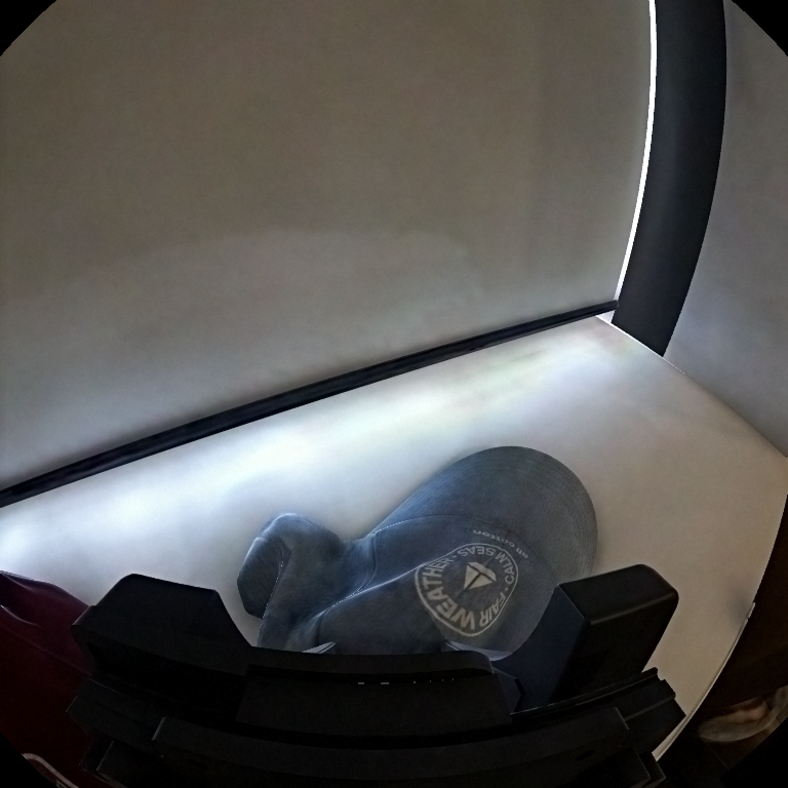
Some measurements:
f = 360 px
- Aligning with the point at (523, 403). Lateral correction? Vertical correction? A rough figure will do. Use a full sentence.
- The alignment correction needed for the point at (523, 403) in the end effector's frame is 0.15 m right and 0.06 m up.
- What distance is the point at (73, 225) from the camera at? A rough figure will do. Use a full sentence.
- Measured from the camera, the point at (73, 225) is 0.14 m away.
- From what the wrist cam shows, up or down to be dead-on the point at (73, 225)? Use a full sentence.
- Pointing the TCP at the point at (73, 225) means moving it in the image up.
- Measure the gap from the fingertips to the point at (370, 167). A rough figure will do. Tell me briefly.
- The point at (370, 167) sits 0.29 m from the gripper's fingertips.
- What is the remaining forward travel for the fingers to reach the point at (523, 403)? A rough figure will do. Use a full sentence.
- The forward offset of the point at (523, 403) from the gripper's fingertips along the gripper's axis is 0.24 m.
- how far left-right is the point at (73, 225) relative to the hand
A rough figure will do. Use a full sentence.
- The horizontal offset in the image from the tool tip to the point at (73, 225) is 0.19 m left.
